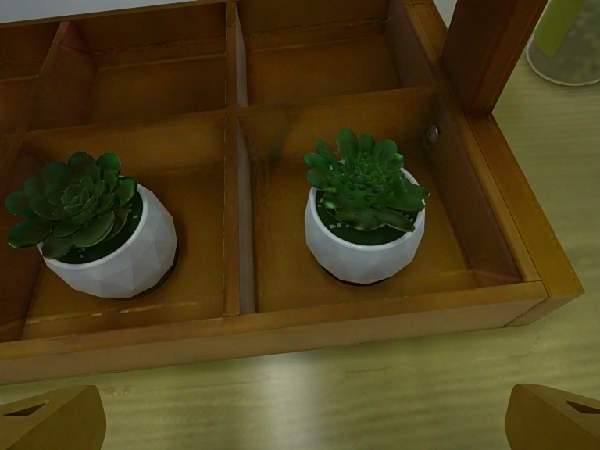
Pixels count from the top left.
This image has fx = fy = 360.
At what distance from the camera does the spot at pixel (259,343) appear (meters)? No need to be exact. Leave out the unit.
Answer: 0.17
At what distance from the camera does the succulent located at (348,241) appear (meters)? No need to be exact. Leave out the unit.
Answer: 0.16
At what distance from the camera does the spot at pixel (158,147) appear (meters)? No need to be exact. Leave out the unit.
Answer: 0.23
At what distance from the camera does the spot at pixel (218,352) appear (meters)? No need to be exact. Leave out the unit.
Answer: 0.17
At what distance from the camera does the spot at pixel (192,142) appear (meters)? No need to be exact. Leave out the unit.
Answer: 0.22
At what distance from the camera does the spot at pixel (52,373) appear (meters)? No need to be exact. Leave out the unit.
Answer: 0.18
